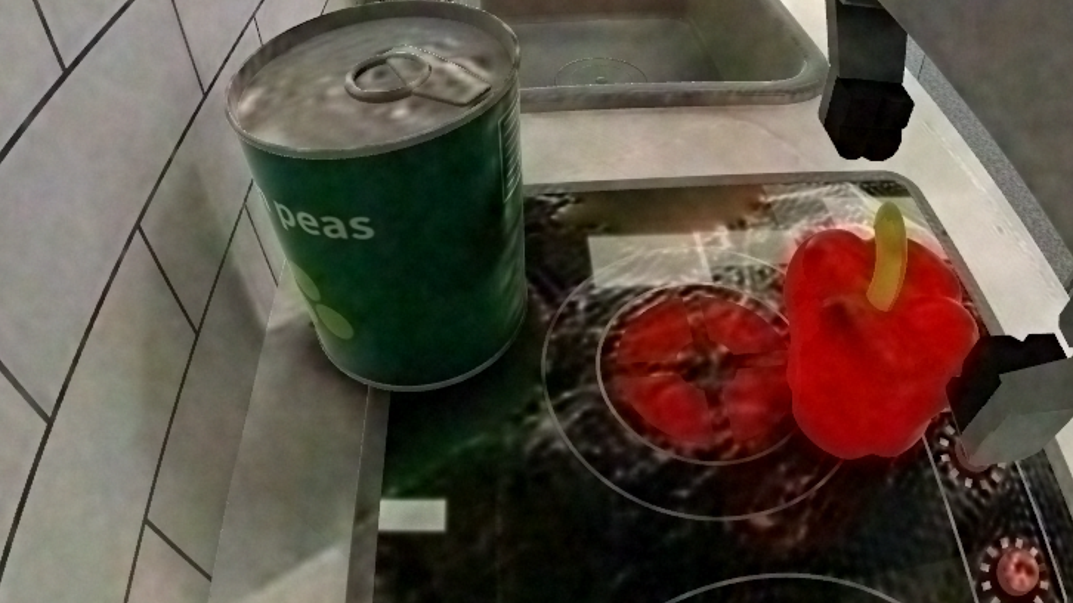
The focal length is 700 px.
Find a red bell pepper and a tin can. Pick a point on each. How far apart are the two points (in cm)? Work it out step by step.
Red bell pepper: at (850, 367), depth ≈ 12.4 cm
Tin can: at (390, 163), depth ≈ 13.0 cm
Gap across the image ≈ 9.8 cm
Depth gap = 13.0 - 12.4 = 0.6 cm
Distance = √(gap across the image² + depth gap²) = √(9.8² + 0.6²) = 9.8 cm
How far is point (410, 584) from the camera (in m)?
0.147
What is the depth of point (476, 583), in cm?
14.7
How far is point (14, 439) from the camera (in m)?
0.091
